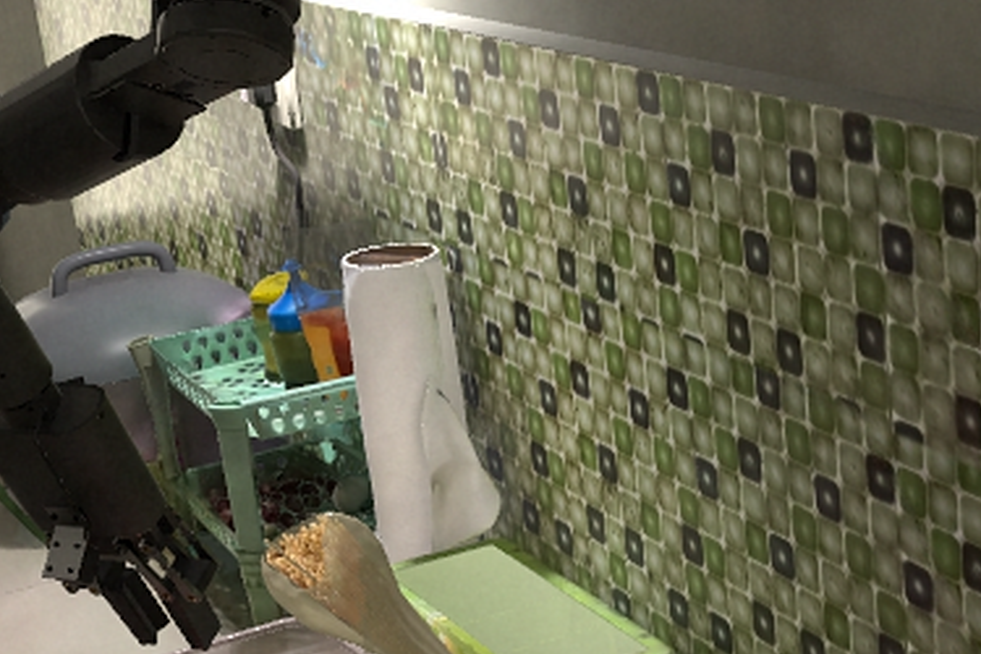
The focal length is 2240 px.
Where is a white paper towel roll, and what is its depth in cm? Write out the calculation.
Pixel: (406, 315)
Edges: (401, 243), (441, 551)
Apparent size = sqrt((441 - 401)**2 + (551 - 243)**2) = 311 px
Real size ~ 25.7 cm
Distance from the camera = focal length * real size / apparent size = 2240 * 25.7 / 311 = 185.1 cm
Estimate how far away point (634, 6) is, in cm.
151.3
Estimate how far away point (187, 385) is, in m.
1.985
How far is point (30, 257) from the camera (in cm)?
335.7
